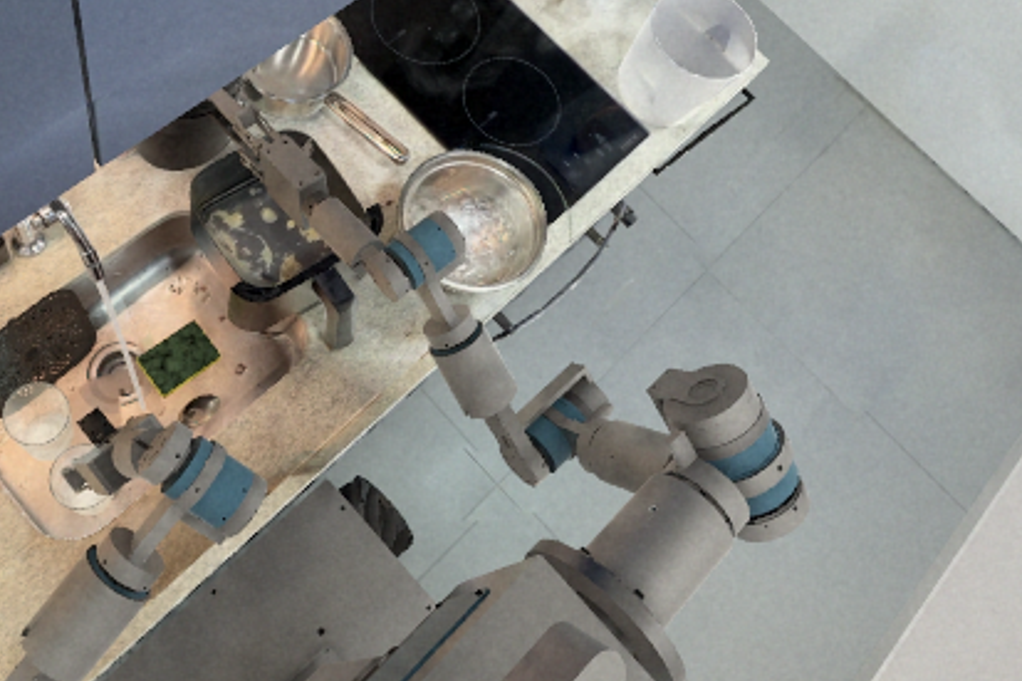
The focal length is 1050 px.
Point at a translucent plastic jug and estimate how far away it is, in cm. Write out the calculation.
Location: (669, 75)
Opposite edges: (624, 100), (737, 5)
Span in the image = sqrt((737 - 624)^2 + (100 - 5)^2) = 148 px
Real span: about 22.4 cm
Distance from the camera = focal length * real span / span in the image = 1050 * 22.4 / 148 = 158.9 cm
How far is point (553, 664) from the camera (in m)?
0.654
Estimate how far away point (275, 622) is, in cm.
181.3
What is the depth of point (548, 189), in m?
1.611
